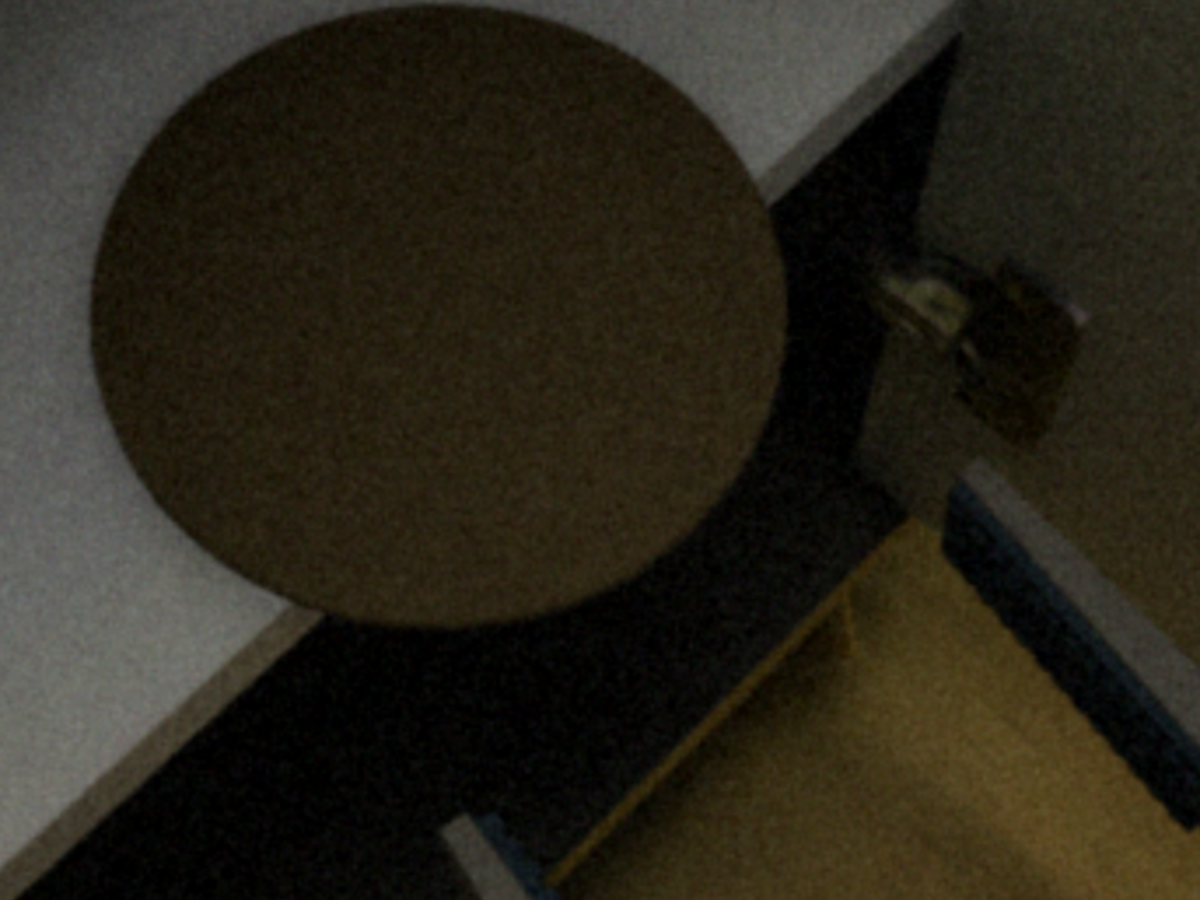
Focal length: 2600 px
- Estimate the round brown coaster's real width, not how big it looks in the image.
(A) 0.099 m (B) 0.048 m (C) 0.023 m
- A
